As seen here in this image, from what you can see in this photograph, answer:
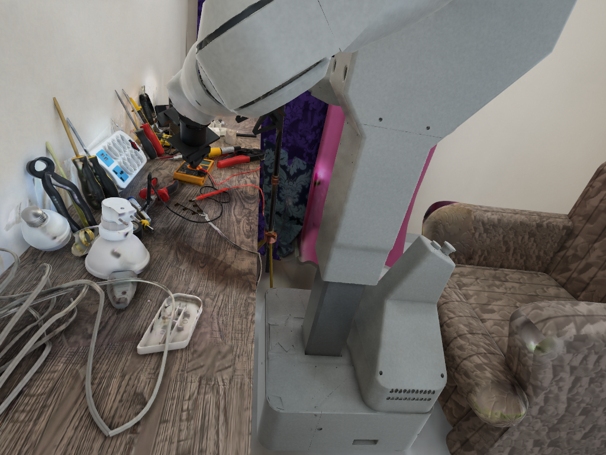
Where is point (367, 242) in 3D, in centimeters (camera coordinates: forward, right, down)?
(85.4, 15.9, 3.5)

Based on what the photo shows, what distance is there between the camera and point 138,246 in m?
0.552

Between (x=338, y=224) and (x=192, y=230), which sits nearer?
(x=192, y=230)

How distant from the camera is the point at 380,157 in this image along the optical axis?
744 mm

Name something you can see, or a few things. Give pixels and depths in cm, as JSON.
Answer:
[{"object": "black handled pliers", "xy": [47, 182], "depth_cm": 53.5}, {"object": "tangled grey cable", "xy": [22, 308], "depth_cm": 38.9}, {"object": "white light bulb", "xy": [54, 229], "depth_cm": 51.9}]

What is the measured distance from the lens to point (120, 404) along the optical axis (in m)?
0.374

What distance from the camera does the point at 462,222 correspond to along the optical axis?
1.288 metres

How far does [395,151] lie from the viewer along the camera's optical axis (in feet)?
2.427

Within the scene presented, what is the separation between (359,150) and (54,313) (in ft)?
1.942

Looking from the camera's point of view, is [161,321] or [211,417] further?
[161,321]

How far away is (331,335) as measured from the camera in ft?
3.468

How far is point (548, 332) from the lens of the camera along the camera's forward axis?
788 millimetres

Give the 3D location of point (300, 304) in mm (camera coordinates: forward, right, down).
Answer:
(1283, -8, 282)

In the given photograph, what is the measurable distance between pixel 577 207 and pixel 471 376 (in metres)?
0.882

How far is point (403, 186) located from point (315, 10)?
0.553 meters

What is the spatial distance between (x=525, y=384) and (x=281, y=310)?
29.12 inches

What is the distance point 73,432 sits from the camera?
342 millimetres
